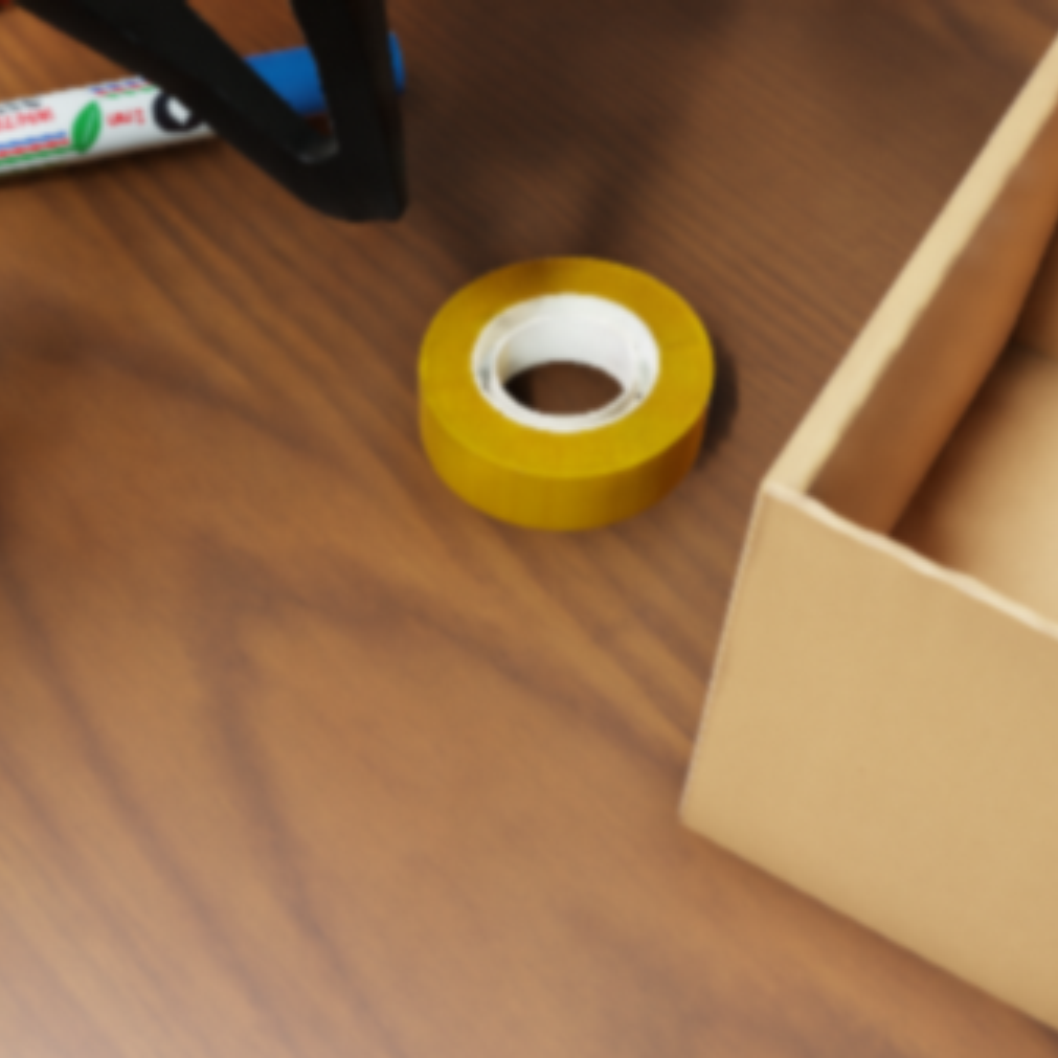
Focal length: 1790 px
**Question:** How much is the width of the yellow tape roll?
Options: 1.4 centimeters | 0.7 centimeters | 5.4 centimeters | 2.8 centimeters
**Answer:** 5.4 centimeters

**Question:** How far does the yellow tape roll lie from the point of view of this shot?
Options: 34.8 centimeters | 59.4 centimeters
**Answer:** 34.8 centimeters

